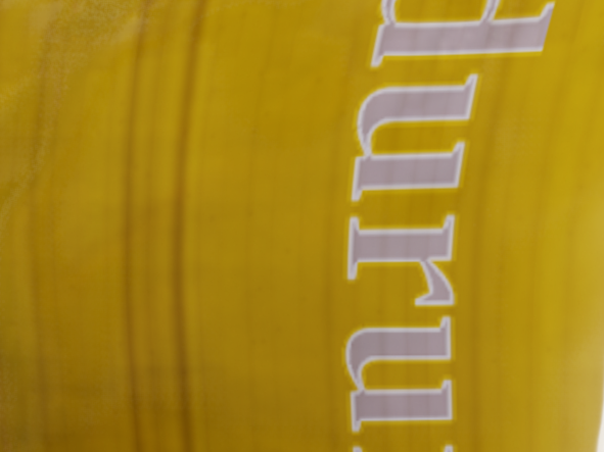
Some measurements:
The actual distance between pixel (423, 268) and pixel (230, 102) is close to 17 millimeters.
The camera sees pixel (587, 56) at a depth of 53 millimeters.
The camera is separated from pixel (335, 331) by 56 millimeters.
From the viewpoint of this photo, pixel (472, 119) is 54 millimeters away.
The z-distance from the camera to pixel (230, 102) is 54 millimeters.
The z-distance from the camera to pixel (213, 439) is 57 millimeters.
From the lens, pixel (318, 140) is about 54 millimeters away.
